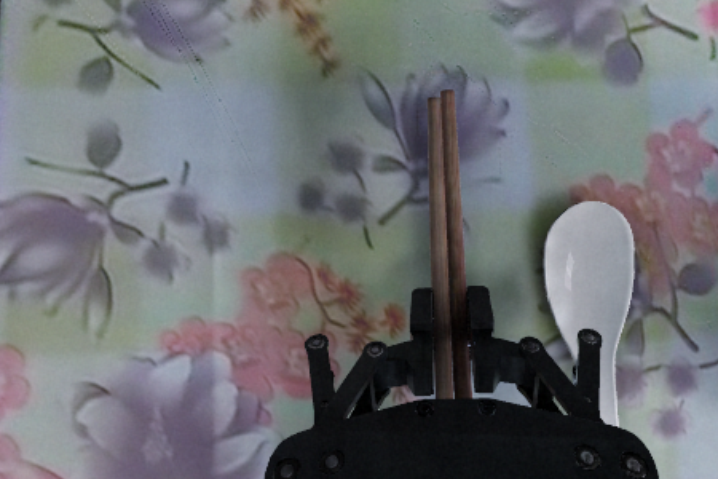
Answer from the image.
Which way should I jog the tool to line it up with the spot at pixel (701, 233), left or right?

right

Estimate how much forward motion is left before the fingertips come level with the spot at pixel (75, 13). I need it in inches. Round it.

approximately 4 in

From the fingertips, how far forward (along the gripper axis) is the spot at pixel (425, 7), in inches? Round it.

approximately 4 in

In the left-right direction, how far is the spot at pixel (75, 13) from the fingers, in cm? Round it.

left by 18 cm

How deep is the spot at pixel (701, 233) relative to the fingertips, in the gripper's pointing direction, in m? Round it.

approximately 0.05 m

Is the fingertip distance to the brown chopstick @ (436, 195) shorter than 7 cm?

yes

